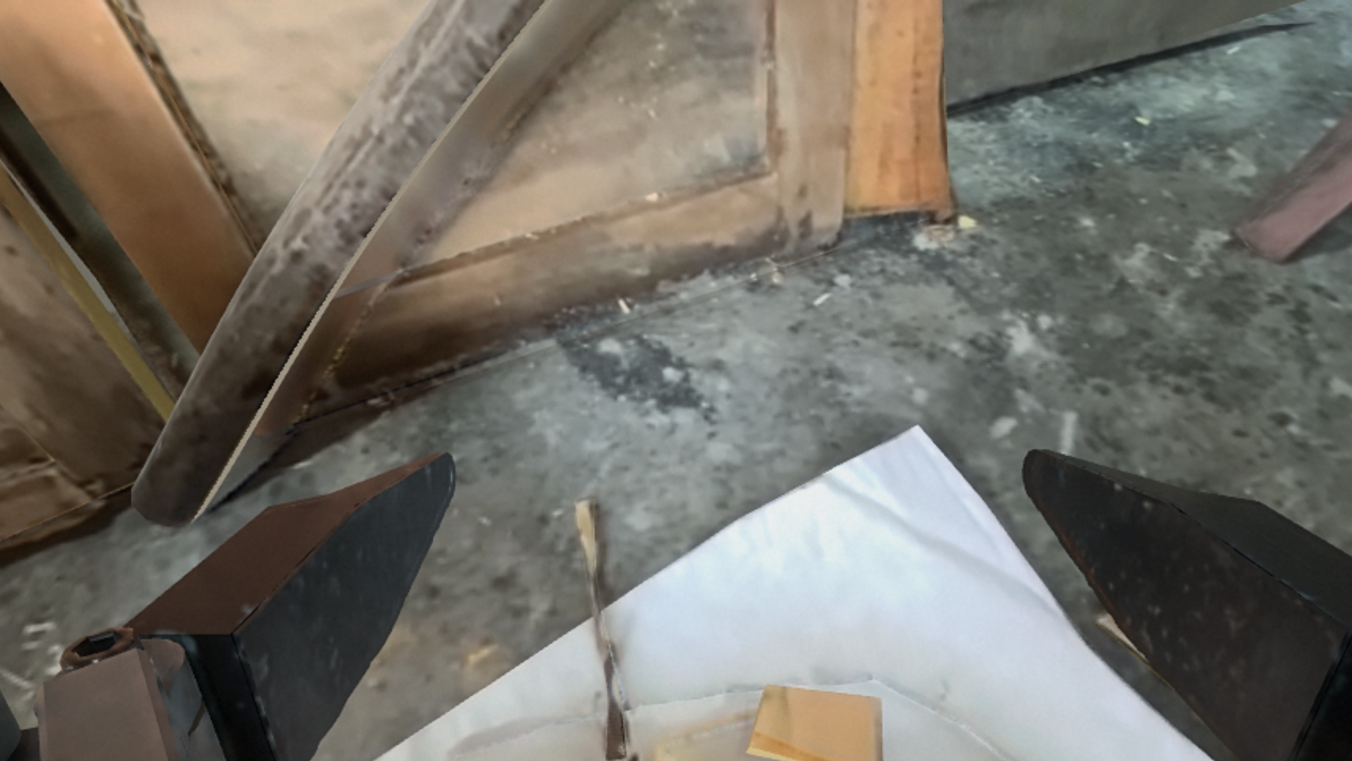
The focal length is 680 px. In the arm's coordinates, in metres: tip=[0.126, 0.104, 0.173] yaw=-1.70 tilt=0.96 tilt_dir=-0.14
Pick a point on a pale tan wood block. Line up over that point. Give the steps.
Pale tan wood block: at (791, 712)
Spot straight below the gripper: (701, 691)
Error right in the picture ≈ 0.034 m
Error up in the picture ≈ -0.017 m
Picture right, in the arm's axes = (cos(yaw), sin(yaw)) = (cos(-1.70), sin(-1.70)) = (-0.129, -0.992)
Picture up, in the arm's axes = (-sin(yaw), cos(yaw)) = (0.992, -0.129)
Move = error right × picture right + error up × picture up = 0.034 × (-0.129, -0.992) + (-0.017) × (0.992, -0.129) = (-0.021, -0.032) m
New position = tip + move = (0.126, 0.104) + (-0.021, -0.032) = (0.105, 0.072) m
Length of the move = √((-0.021)² + (-0.032)²) = 0.038 m
Lined up to begin with (within 0.02 m)? 0.038 ≥ 0.02, so no
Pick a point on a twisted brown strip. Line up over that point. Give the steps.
Twisted brown strip: at (612, 753)
Spot straight below the gripper: (701, 691)
Error right in the picture ≈ -0.037 m
Error up in the picture ≈ -0.031 m
Picture right, in the arm's axes = (cos(yaw), sin(yaw)) = (cos(-1.70), sin(-1.70)) = (-0.129, -0.992)
Picture up, in the arm's axes = (-sin(yaw), cos(yaw)) = (0.992, -0.129)
Move = error right × picture right + error up × picture up = -0.037 × (-0.129, -0.992) + (-0.031) × (0.992, -0.129) = (-0.026, 0.041) m
New position = tip + move = (0.126, 0.104) + (-0.026, 0.041) = (0.100, 0.145) m
Length of the move = √((-0.026)² + 0.041²) = 0.049 m
Lined up to begin with (within 0.02 m)? 0.049 ≥ 0.02, so no
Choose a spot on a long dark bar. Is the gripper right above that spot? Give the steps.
Long dark bar: at (236, 369)
Spot straight below the gripper: (701, 691)
Error right in the picture ≈ -0.208 m
Error up in the picture ≈ 0.119 m
Picture right, in the arm's axes = (cos(yaw), sin(yaw)) = (cos(-1.70), sin(-1.70)) = (-0.129, -0.992)
Picture up, in the arm's axes = (-sin(yaw), cos(yaw)) = (0.992, -0.129)
Move = error right × picture right + error up × picture up = -0.208 × (-0.129, -0.992) + 0.119 × (0.992, -0.129) = (0.145, 0.191) m
New position = tip + move = (0.126, 0.104) + (0.145, 0.191) = (0.271, 0.295) m
Length of the move = √(0.145² + 0.191²) = 0.240 m
Lined up (within 0.02 m)? 0.240 ≥ 0.02, so no
